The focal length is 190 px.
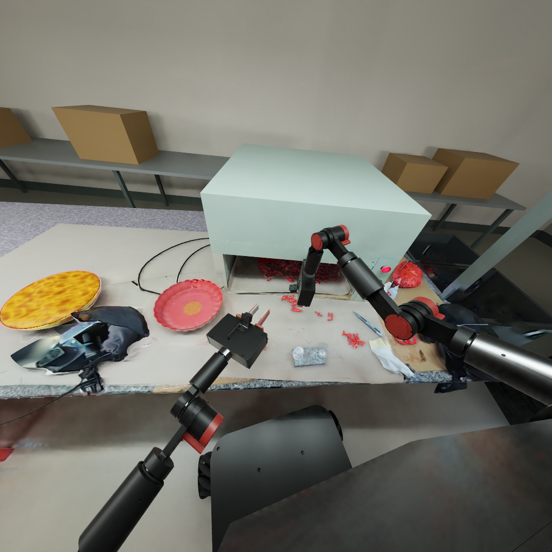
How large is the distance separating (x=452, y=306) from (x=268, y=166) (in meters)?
1.01

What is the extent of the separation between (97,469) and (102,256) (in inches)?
41.14

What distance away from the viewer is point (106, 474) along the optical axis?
0.91 m

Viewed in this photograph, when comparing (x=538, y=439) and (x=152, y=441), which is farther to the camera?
(x=152, y=441)

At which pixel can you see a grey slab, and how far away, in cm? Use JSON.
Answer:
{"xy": [312, 352], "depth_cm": 66.2}

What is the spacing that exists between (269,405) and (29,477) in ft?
3.83

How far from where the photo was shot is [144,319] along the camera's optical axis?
72.0cm

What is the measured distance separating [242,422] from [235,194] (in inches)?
48.13

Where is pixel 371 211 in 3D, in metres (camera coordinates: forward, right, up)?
(0.572, 0.289, 0.196)

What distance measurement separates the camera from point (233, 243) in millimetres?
674

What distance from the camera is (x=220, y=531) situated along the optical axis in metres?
0.64

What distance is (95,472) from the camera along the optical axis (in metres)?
0.91

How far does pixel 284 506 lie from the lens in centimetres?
21.1

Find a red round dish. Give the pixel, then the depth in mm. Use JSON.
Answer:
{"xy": [189, 295], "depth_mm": 813}

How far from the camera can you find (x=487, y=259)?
0.74 m

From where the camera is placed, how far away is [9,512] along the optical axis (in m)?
0.81

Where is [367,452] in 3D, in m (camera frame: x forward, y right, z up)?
(1.047, 0.509, -0.981)

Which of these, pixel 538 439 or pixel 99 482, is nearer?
pixel 538 439

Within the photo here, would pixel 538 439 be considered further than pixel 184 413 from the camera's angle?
No

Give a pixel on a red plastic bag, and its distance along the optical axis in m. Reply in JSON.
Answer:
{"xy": [410, 272], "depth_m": 0.967}
